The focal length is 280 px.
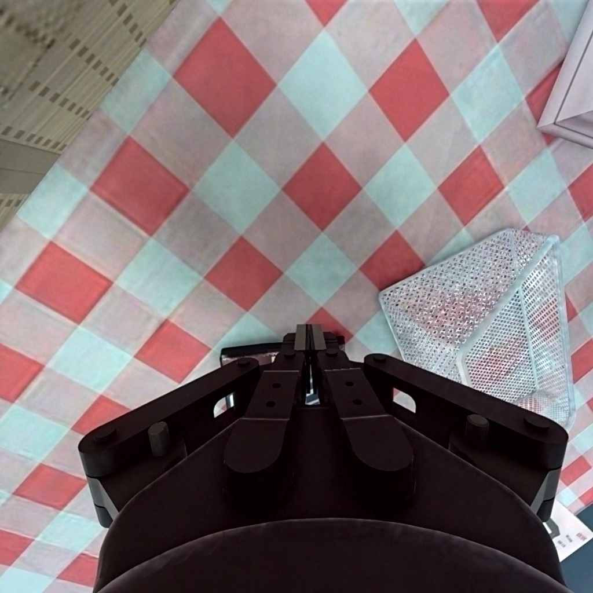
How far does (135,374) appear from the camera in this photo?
20.8 cm

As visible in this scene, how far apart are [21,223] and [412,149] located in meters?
0.251

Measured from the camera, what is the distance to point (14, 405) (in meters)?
0.199

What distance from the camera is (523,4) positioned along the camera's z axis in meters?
0.172

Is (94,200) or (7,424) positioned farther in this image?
(7,424)

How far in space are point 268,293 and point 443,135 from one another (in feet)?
0.539

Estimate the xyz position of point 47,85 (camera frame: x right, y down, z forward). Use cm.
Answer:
(-26.5, -22.3, 29.3)

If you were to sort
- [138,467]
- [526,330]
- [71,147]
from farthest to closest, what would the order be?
[526,330]
[71,147]
[138,467]

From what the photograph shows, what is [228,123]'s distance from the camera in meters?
0.166

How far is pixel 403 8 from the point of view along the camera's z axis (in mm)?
162

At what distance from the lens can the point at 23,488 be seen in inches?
8.80

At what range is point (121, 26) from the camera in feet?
0.995

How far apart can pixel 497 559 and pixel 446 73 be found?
240 mm

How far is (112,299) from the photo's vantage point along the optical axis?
0.615 feet

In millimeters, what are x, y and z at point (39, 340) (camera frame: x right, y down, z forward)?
(-175, 30, 188)

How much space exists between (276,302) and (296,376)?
123mm

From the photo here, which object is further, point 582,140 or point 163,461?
point 582,140
